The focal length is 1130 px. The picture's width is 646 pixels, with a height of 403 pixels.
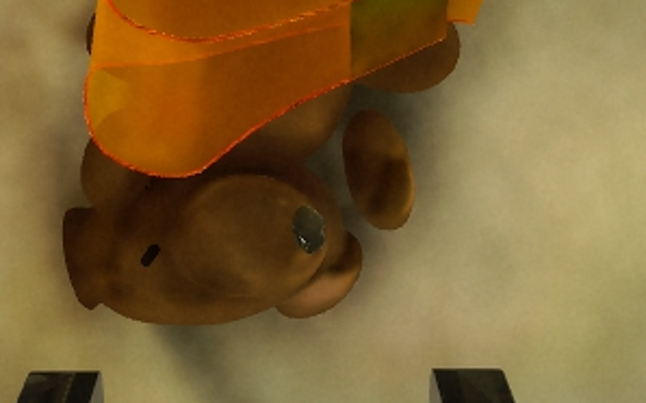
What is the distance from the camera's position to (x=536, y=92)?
15.5 centimetres

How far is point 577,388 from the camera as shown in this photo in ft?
0.550

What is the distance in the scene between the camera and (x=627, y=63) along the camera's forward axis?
0.492ft

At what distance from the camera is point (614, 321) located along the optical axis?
163 mm

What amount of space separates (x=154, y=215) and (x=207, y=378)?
4.3 cm

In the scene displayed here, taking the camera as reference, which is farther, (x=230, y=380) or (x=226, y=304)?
(x=230, y=380)

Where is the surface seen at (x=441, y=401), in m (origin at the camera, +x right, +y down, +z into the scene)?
(0.012, 0.020, 0.114)

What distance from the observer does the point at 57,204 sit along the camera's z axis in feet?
0.506

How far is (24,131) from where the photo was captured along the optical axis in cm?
13.9

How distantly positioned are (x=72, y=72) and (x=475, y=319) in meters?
0.068

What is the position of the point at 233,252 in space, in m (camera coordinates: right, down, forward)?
(-0.011, 0.006, 0.141)

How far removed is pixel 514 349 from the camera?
168mm

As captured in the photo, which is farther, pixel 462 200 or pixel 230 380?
pixel 230 380

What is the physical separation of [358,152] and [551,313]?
3.8 cm

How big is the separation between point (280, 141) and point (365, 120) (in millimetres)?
12

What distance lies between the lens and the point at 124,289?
15.3 cm

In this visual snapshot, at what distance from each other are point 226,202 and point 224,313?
0.078 feet

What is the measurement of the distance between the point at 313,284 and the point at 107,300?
1.17 inches

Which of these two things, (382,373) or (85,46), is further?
(382,373)

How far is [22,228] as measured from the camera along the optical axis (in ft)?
0.480

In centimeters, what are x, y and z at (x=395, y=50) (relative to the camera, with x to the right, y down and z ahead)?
(0.8, -1.7, 12.5)
